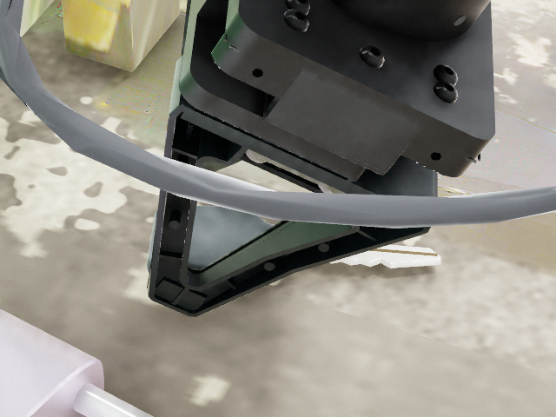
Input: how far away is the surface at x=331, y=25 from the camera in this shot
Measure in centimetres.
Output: The depth is 48 cm.
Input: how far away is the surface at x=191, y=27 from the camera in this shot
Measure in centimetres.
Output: The depth is 49 cm.
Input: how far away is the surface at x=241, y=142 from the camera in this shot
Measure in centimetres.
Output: The depth is 48 cm.
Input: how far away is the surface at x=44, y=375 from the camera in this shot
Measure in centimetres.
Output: The depth is 51 cm.
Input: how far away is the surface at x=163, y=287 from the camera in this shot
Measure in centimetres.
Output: The depth is 54 cm.
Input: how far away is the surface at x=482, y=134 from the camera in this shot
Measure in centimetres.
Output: The depth is 48 cm.
